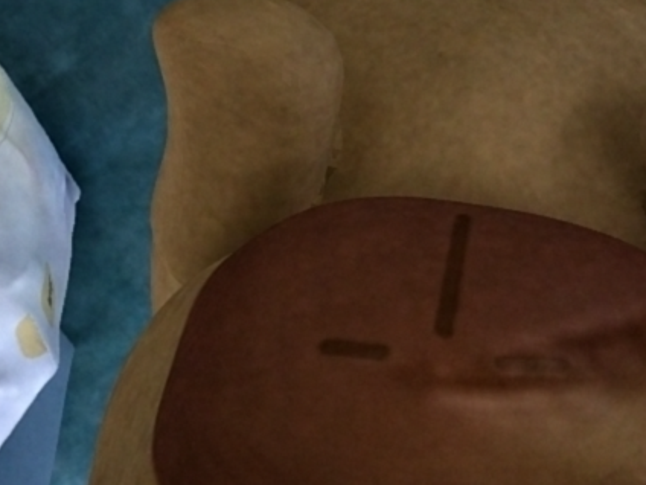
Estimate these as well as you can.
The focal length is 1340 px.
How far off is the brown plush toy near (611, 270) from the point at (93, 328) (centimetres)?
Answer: Roughly 38.3 centimetres.
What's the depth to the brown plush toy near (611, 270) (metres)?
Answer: About 0.143 metres from the camera.
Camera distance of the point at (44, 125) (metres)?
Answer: About 0.478 metres from the camera.
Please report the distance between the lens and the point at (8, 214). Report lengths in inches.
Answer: About 15.5 inches from the camera.
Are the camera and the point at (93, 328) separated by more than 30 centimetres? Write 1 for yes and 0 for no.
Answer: 1
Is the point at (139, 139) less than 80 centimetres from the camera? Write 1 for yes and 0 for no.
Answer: 1
